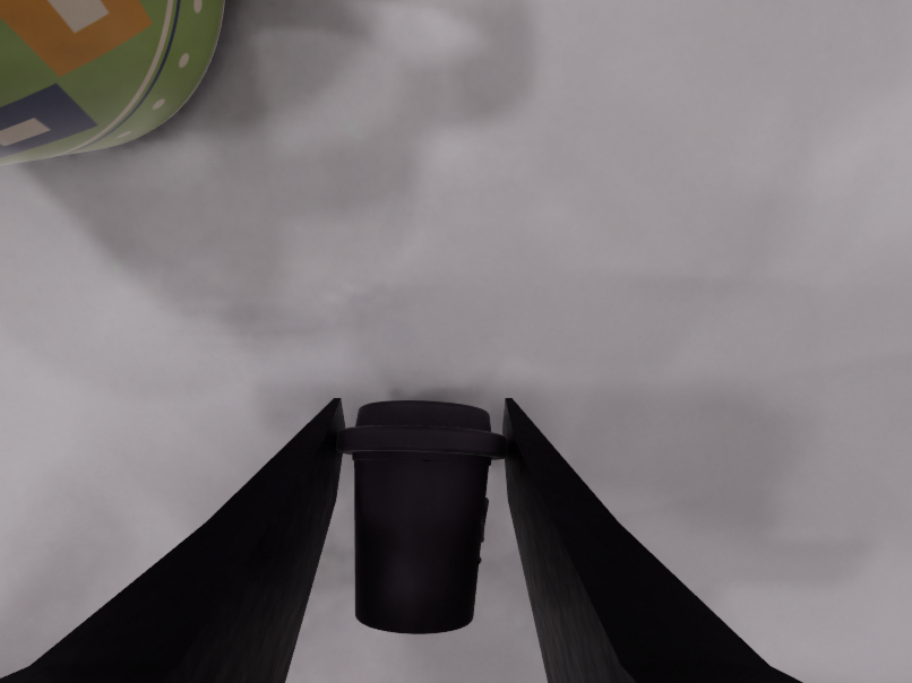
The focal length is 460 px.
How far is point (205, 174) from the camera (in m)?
0.107
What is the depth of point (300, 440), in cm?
8.8
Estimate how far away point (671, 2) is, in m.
0.092
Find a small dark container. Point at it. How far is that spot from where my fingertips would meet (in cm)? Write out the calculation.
Where the fingertips would meet: at (423, 420), depth ≈ 10.6 cm
Small dark container: at (415, 525), depth ≈ 8.4 cm
Ahead = object depth − fingertip depth = 8.4 − 10.6 = -2.2 cm
Right of the fingertips ≈ 0.0 cm
Down from the fingertips ≈ 1.5 cm
Distance = √(ahead² + right² + down²) = √((-2.2)² + 0.0² + 1.5²) = 2.7 cm
